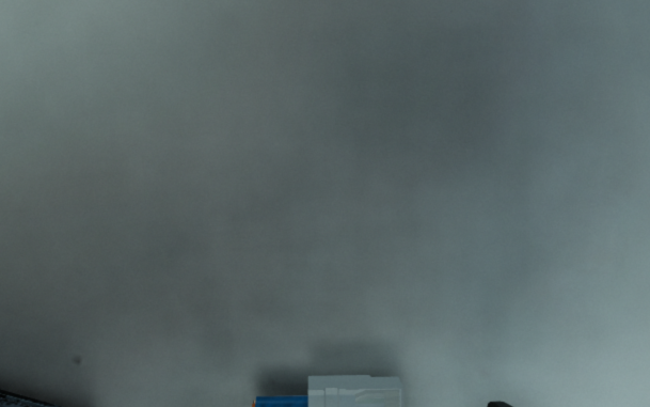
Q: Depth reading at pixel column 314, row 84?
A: 3.9 inches.
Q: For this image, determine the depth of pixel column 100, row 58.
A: 3.9 inches.
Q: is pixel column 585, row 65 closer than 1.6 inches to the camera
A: No.
